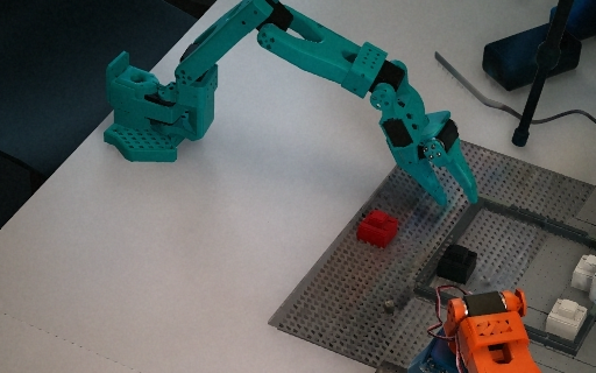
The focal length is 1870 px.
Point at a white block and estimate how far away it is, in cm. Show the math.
Location: (563, 325)
Opposite edges: (559, 336), (572, 300)
Size in pixels = √((572 − 559)² + (336 − 300)²) = 38 px
Real size ≈ 3.8 cm
Distance from the camera = focal length × real size / size in pixels = 1870 × 3.8 / 38 = 187.0 cm
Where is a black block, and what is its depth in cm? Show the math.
Location: (454, 266)
Opposite edges: (451, 280), (462, 246)
Size in pixels = √((462 − 451)² + (280 − 246)²) = 36 px
Real size ≈ 3.8 cm
Distance from the camera = focal length × real size / size in pixels = 1870 × 3.8 / 36 = 197.4 cm
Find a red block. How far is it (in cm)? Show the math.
Location: (381, 230)
Opposite edges: (361, 222), (394, 235)
Size in pixels = √((394 − 361)² + (235 − 222)²) = 35 px
Real size ≈ 4.0 cm
Distance from the camera = focal length × real size / size in pixels = 1870 × 4.0 / 35 = 213.7 cm
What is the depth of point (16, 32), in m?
2.829
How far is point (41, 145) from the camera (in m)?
2.563
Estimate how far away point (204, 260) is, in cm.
197.3
